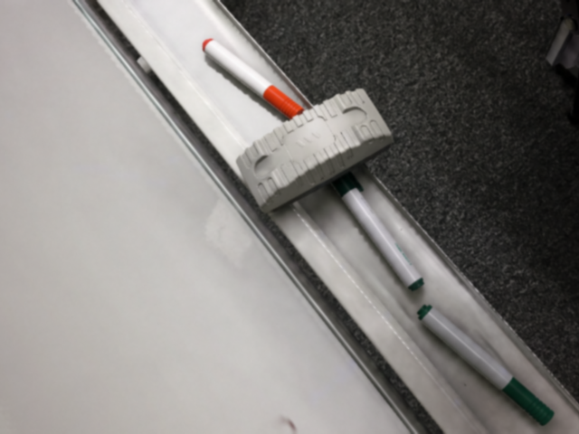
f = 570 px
est. distance the grey whiteboard eraser @ (312, 138) to the white marker @ (376, 226) - 10.3 cm
est. distance pixel (477, 172) to pixel (427, 80) - 22.3 cm
est. distance pixel (515, 254) to pixel (217, 208) - 94.4 cm
